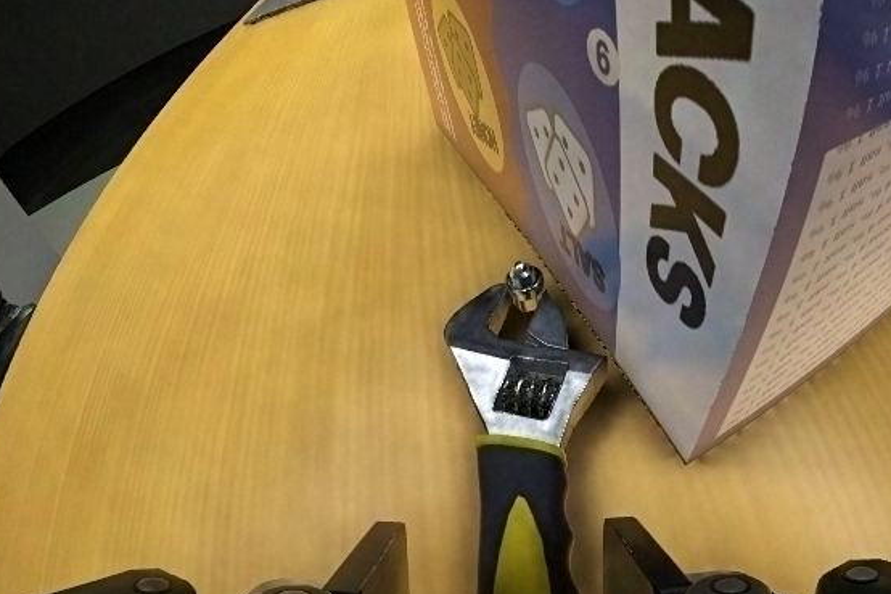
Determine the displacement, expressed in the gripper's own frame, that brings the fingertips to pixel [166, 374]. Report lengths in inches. 6.1 in to the left / 1.3 in up / 3.9 in forward
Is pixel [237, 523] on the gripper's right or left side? left
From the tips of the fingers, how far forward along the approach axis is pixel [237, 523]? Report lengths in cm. approx. 5.2 cm
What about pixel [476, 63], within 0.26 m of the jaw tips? yes
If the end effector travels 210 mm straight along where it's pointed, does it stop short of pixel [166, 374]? no
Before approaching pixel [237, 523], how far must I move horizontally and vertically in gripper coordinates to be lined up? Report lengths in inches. 3.6 in to the left / 0.6 in down
